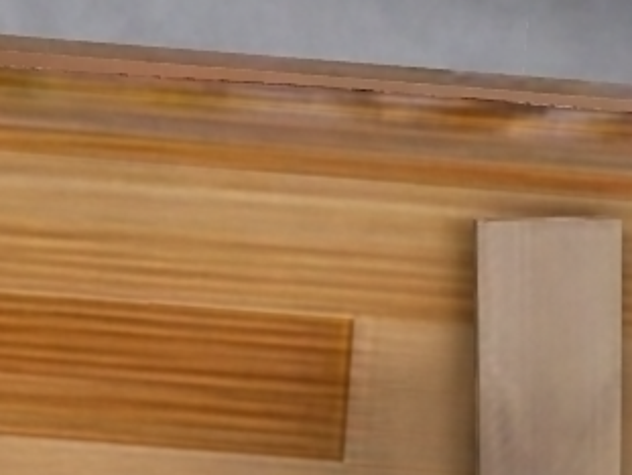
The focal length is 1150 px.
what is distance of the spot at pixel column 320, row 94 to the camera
244mm
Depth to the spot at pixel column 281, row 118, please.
245mm
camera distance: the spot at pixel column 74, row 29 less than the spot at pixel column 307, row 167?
no
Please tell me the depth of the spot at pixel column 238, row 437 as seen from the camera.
248mm
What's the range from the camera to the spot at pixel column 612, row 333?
227mm
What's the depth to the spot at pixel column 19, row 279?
251mm
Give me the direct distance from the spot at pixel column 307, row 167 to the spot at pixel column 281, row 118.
11mm
